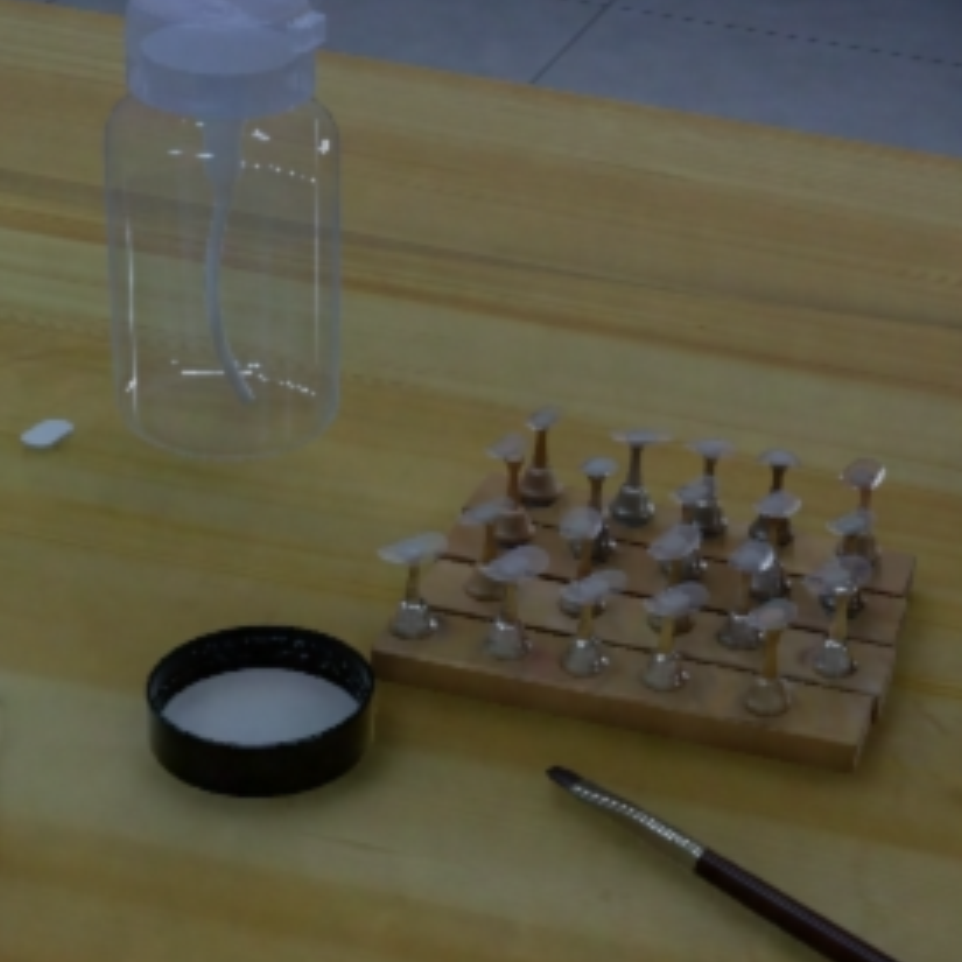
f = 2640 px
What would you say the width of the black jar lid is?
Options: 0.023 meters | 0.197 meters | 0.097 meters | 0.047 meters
0.047 meters
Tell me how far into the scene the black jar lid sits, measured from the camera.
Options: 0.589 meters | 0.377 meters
0.589 meters
